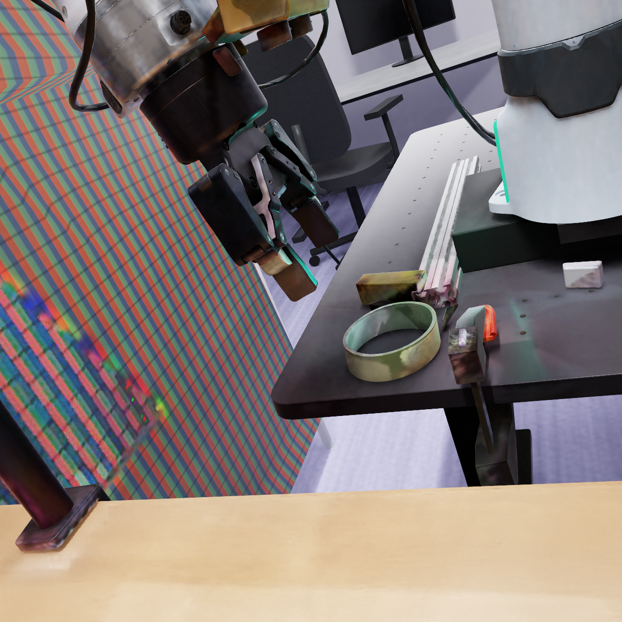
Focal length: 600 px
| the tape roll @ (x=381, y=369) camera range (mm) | 481 |
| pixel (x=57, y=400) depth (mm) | 916 |
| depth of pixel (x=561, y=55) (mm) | 444 |
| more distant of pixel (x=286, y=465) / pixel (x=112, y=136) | pixel (x=286, y=465) |
